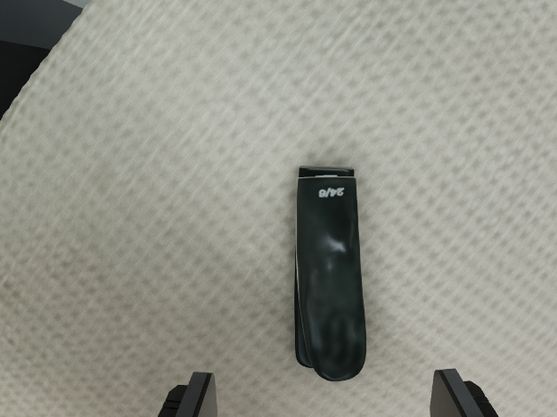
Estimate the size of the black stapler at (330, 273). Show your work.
Physical span ≈ 11.8 cm
Edge pixels: (330, 165), (330, 381)
Apparent span = 381 - 165 = 216 px
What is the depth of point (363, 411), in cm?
29.4
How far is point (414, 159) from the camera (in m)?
0.278
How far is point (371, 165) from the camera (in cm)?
27.8
